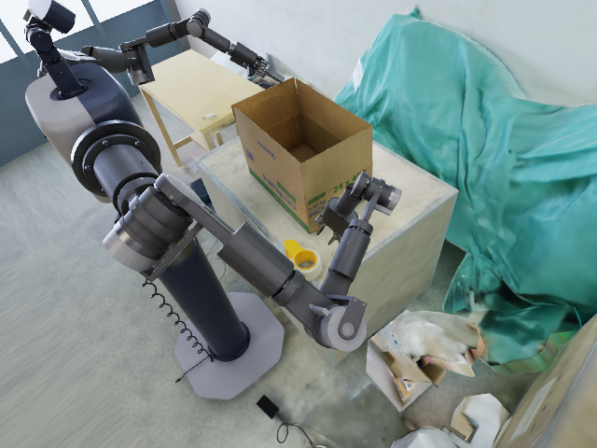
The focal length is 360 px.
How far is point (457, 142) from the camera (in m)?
1.47
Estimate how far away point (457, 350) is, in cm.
128.3
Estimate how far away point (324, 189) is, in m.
1.18
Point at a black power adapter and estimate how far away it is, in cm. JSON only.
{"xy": [262, 402], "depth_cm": 160.3}
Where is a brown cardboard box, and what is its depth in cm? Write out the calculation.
Position in the image: (279, 131)
Endpoints: (259, 181), (339, 104)
Apparent size = √((339 - 259)² + (181 - 104)²) = 111 px
Real size ≈ 43.0 cm
Distance from the camera = focal length × real size / apparent size = 360 × 43.0 / 111 = 139.5 cm
